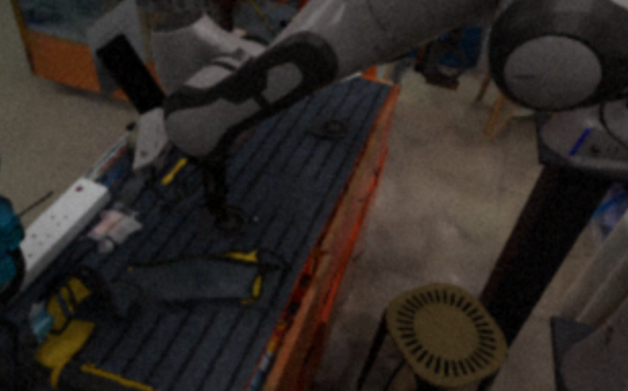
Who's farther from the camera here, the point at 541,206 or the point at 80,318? The point at 541,206
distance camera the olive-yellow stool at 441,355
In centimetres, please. ~120.0 centimeters
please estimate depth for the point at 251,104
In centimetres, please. ~56.2 centimeters
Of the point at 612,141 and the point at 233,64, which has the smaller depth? The point at 233,64
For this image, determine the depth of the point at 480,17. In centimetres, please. ~48.1 centimeters
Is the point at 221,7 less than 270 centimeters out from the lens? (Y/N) Y
